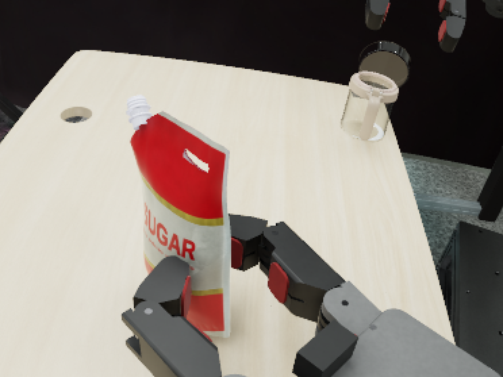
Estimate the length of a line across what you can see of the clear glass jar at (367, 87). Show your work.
Physical span ≈ 7.7 cm
Endpoints: (350, 80), (396, 100)
Span in pixels = √((396 − 350)² + (100 − 80)²) = 50 px
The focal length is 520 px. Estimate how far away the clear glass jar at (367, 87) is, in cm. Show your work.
Distance from the camera = focal length × physical span ÷ span in pixels = 520 × 7.7 ÷ 50 = 80.1 cm
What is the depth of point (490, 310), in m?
1.040
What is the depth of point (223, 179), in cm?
36.6
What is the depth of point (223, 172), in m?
0.364
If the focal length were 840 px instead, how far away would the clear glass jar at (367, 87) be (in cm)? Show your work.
Distance from the camera = focal length × physical span ÷ span in pixels = 840 × 7.7 ÷ 50 = 129.4 cm
